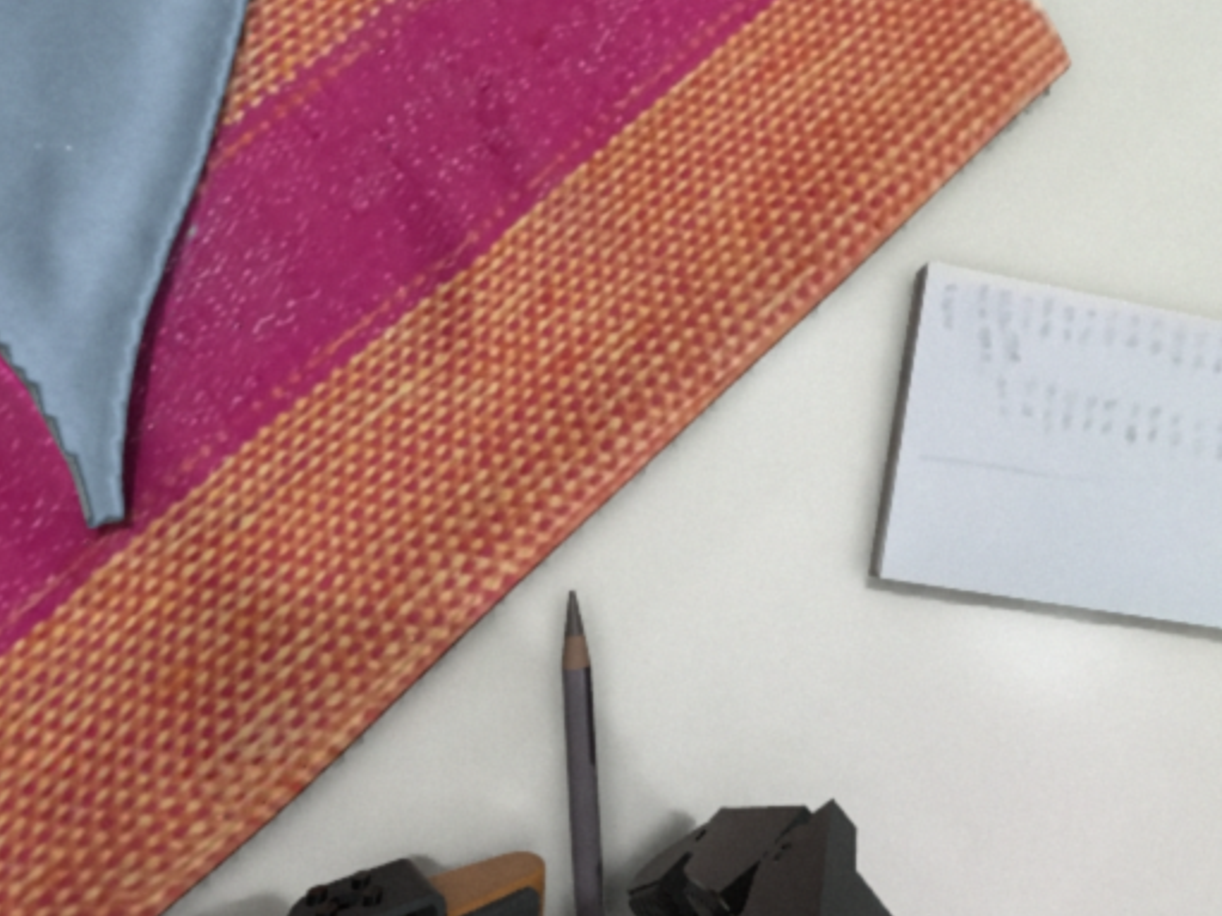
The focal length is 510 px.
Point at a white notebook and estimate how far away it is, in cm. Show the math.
Pixel: (1017, 395)
Edge pixels: (1146, 616), (1193, 316)
Apparent size = sqrt((1193 - 1146)^2 + (616 - 316)^2) = 304 px
True size: about 10.0 cm
Distance from the camera = focal length * true size / apparent size = 510 * 10.0 / 304 = 16.8 cm
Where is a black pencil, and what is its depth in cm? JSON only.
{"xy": [579, 838], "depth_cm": 14.3}
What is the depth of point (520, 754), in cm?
15.3
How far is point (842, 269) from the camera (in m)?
0.165
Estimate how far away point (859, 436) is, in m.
0.167
